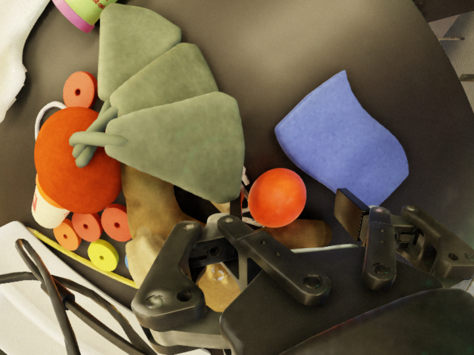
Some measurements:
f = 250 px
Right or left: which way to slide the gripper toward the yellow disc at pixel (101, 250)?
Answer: Left
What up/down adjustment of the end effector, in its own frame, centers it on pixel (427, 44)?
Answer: 13.4 cm up
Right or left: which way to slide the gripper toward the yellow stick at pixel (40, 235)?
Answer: Left
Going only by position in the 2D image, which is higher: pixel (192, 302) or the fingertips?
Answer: The fingertips
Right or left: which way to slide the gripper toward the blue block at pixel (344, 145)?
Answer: Right
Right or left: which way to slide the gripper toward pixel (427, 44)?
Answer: Right
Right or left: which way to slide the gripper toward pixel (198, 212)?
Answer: Left
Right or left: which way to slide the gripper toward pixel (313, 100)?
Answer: Right
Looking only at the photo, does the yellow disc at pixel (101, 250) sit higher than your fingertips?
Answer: No
